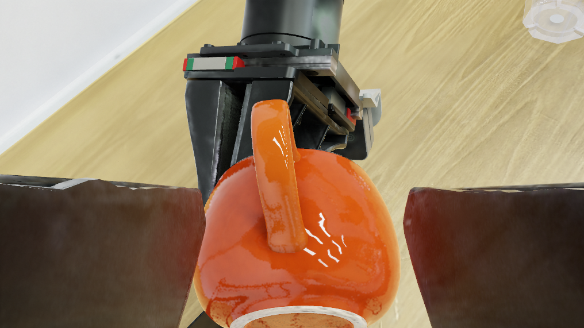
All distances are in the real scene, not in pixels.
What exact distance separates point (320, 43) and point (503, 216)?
0.16 m

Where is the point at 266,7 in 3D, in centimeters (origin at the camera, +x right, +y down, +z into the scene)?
(-1.3, -8.3, 22.9)

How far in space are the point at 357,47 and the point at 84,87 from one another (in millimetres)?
382

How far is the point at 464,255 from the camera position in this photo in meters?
0.07

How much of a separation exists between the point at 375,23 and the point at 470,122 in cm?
18.4

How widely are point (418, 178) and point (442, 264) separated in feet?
1.16

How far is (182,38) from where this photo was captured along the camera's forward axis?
60.3cm

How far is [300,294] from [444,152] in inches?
12.74

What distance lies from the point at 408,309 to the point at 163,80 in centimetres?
40.8

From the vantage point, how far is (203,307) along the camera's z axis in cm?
16.4

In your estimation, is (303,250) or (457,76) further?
(457,76)

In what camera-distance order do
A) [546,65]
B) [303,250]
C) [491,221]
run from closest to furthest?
[491,221]
[303,250]
[546,65]

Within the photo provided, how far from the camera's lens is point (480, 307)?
2.38 inches

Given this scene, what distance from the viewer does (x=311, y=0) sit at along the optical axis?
228mm

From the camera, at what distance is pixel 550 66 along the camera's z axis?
1.481 ft

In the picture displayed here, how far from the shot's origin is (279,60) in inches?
7.99

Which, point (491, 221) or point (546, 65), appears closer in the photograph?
point (491, 221)

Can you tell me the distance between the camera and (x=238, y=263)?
143 millimetres

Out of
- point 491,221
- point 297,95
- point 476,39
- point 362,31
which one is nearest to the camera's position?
point 491,221

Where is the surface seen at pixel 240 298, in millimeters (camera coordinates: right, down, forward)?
(-17, 46, 146)

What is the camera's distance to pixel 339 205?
149 mm

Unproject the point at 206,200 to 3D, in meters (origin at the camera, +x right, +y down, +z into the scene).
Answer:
(-0.039, 0.016, 0.196)

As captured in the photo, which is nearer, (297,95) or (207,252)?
(207,252)
